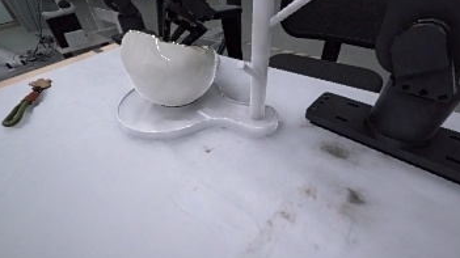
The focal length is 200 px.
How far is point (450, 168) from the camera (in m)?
0.198
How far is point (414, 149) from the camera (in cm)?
21.7
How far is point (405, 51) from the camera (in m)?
0.166
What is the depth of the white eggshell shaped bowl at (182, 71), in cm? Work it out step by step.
True size ≈ 12.5 cm
Opposite edges: (120, 58), (212, 82)
Size in pixels = √((212 - 120)² + (82 - 58)²) = 95 px
Depth = focal length · true size / size in pixels = 200 · 12.5 / 95 = 26.3 cm
